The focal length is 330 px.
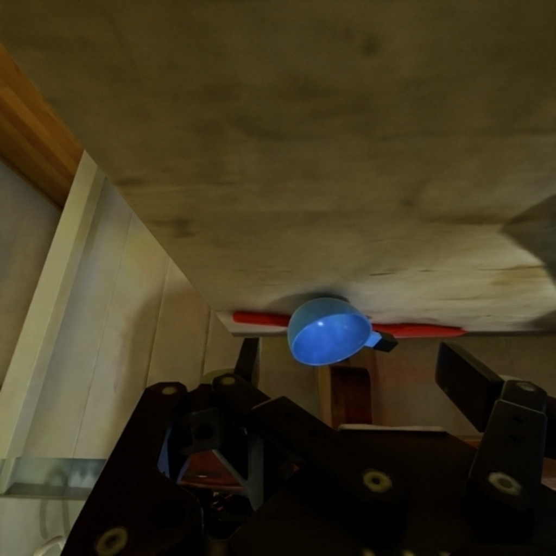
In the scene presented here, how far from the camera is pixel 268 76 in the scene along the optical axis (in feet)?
0.344

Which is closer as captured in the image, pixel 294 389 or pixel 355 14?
pixel 355 14

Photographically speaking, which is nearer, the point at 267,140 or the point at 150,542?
the point at 150,542

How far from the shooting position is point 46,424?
464mm

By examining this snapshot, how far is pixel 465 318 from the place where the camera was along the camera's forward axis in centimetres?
34.0

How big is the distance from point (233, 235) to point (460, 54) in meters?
0.134

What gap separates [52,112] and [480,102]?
1463mm

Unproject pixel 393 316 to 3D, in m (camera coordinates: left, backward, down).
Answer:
(-0.120, -0.337, 0.040)

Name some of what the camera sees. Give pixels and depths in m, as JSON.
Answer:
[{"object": "long red utensil", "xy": [419, 333], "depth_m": 0.364}, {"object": "blue container", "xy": [327, 342], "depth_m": 0.307}]

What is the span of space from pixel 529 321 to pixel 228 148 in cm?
37.3

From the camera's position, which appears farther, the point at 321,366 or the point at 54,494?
the point at 54,494

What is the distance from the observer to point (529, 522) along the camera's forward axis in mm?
62

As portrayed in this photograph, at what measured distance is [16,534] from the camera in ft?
1.316

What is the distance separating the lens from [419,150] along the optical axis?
0.132 meters

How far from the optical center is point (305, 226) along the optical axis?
185 millimetres

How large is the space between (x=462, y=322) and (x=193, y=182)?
0.326 meters

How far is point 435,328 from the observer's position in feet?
1.167

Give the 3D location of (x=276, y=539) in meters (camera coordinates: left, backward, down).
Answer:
(0.000, -0.061, 0.049)
